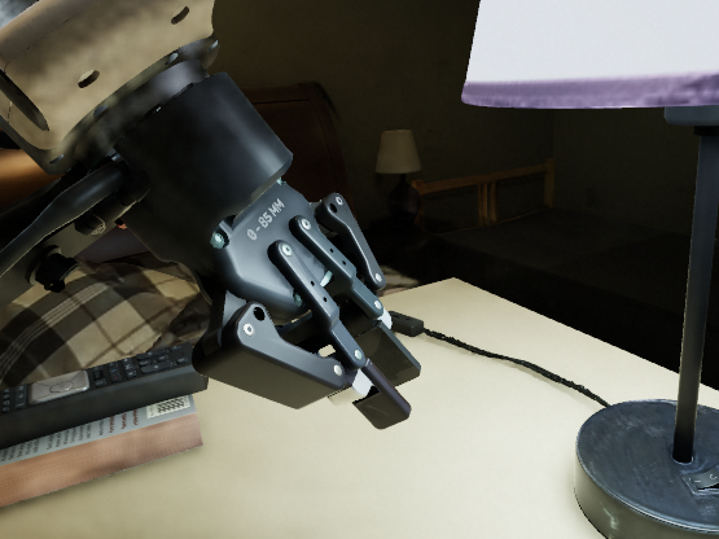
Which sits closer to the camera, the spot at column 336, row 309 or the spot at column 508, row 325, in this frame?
The spot at column 336, row 309
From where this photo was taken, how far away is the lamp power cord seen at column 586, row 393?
Approximately 41.9 centimeters
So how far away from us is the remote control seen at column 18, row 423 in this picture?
Approximately 38.6 centimeters
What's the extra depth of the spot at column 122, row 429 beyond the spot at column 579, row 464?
Approximately 8.2 centimeters
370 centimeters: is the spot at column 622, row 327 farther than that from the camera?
No
